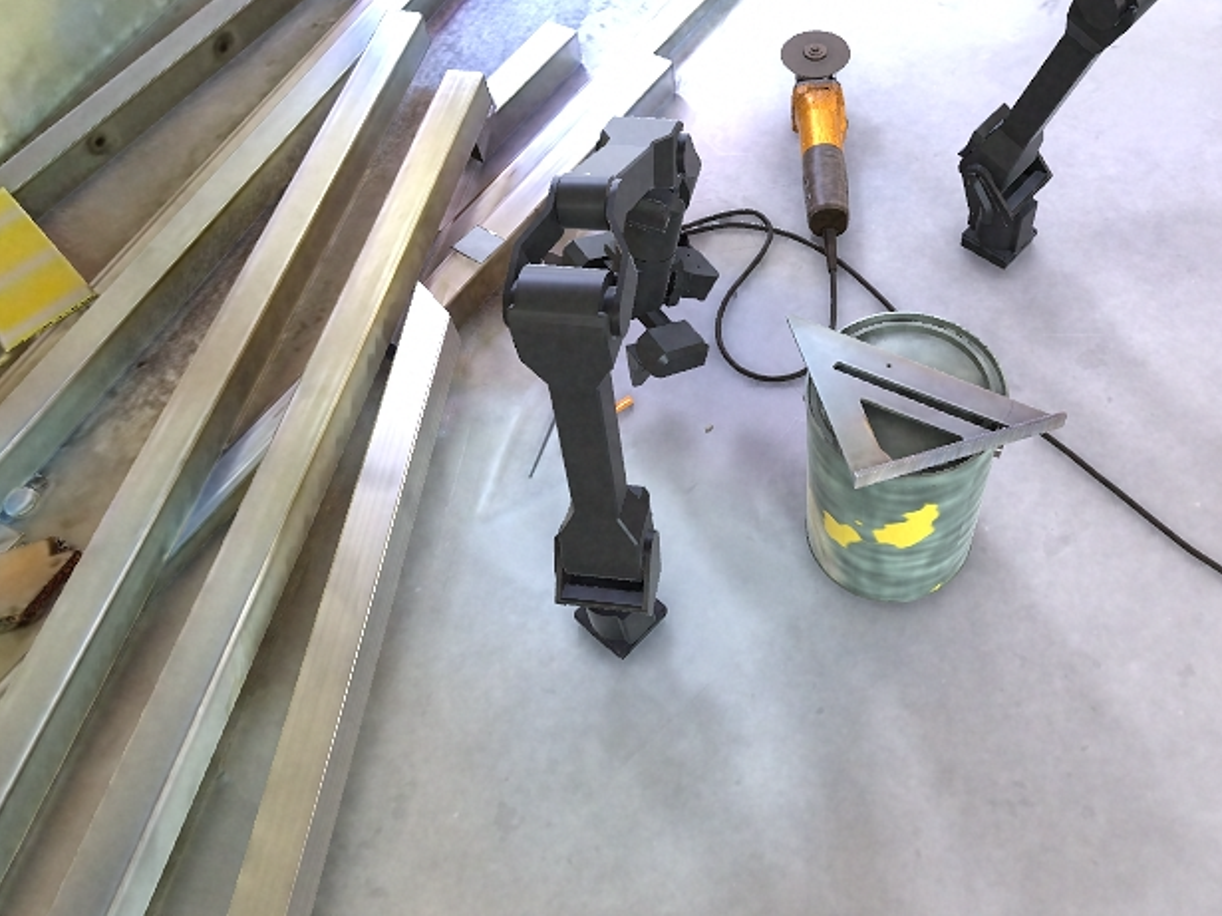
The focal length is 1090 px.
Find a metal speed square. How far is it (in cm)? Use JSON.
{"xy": [869, 461], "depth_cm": 83.5}
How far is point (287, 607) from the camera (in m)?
1.063
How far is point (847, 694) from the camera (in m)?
0.990
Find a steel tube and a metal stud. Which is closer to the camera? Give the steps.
Steel tube: at (112, 610), depth ≈ 99.8 cm
Metal stud: at (281, 817), depth ≈ 87.0 cm
Comparison: 87.0 < 99.8
Closer to the camera: metal stud
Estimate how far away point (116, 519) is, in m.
1.037
